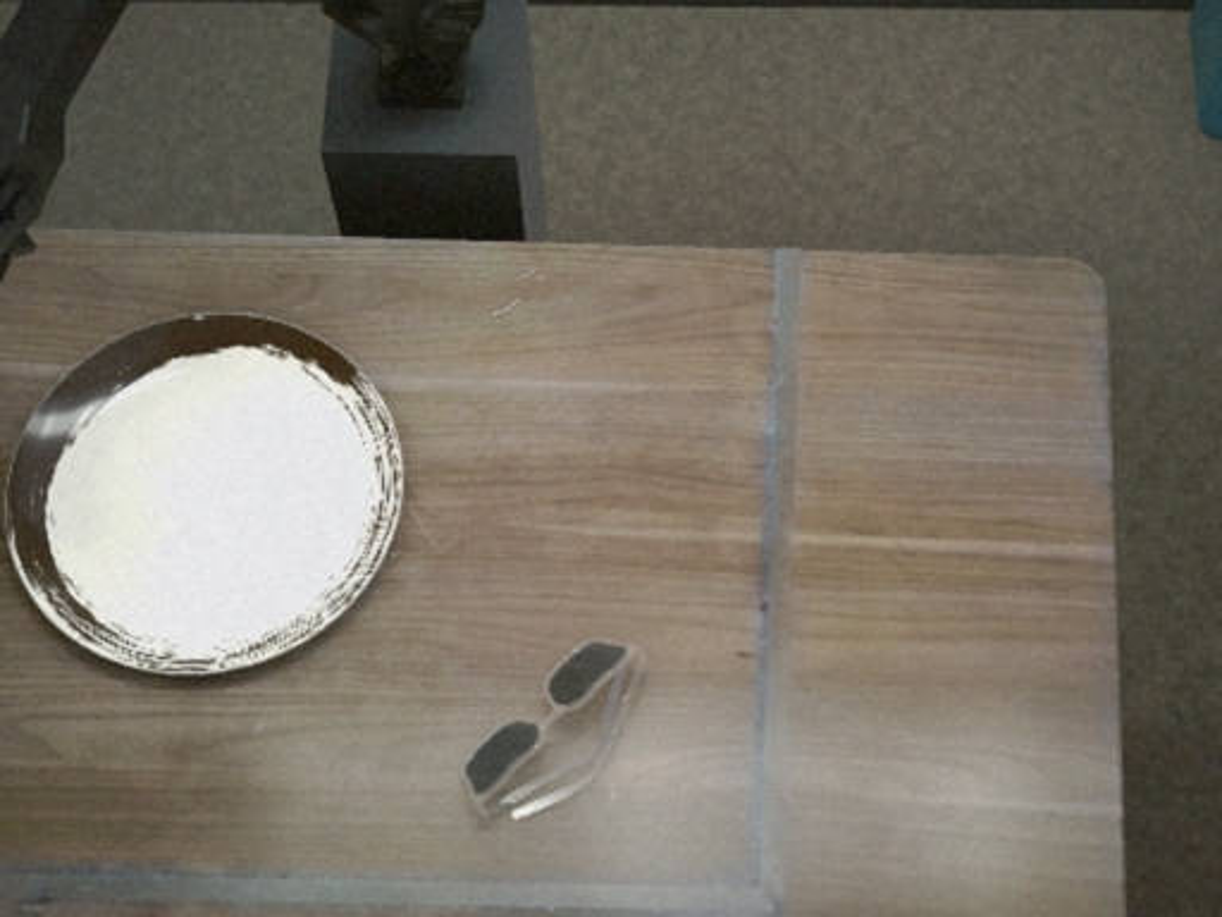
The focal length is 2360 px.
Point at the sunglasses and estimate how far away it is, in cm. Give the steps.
Location: (566, 696)
Edges: (482, 814), (644, 652)
Apparent span = √((644 - 482)² + (814 - 652)²) = 229 px
Actual span ≈ 14.3 cm
Distance = focal length × actual span / apparent span = 2360 × 14.3 / 229 = 147.4 cm
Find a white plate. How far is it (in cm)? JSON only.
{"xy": [278, 445], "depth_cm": 157.8}
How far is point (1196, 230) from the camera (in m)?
2.638
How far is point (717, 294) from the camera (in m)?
1.624
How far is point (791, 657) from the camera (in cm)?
150.7
